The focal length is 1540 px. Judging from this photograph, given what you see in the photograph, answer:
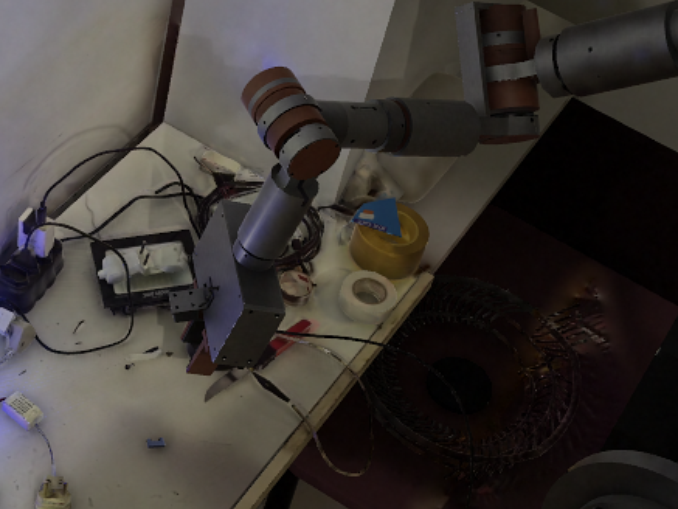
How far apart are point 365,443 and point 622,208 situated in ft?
1.82

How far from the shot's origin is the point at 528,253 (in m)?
2.31

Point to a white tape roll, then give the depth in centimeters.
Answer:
[362,315], 177.2 centimeters

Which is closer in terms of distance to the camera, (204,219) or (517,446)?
(204,219)

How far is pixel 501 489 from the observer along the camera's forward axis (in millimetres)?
1995

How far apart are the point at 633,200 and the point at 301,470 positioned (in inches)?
25.87

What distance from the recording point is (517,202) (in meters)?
2.35

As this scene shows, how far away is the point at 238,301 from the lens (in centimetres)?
144.5

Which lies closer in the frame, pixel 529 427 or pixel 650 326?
pixel 529 427

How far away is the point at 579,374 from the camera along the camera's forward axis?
2086 mm

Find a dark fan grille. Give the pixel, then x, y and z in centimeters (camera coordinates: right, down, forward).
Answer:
[515,300], at (24.8, 6.4, 215.8)

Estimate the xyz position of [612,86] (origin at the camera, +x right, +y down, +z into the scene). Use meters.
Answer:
(0.272, -0.168, 1.531)

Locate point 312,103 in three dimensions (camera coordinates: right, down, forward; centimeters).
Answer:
(-2.4, -13.8, 140.2)

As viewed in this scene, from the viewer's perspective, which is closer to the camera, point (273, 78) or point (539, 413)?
point (273, 78)

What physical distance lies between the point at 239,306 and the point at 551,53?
16.27 inches

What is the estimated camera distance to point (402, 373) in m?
2.09

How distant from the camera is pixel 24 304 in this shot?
5.488ft

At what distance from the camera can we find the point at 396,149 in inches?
59.30

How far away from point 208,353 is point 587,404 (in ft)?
2.58
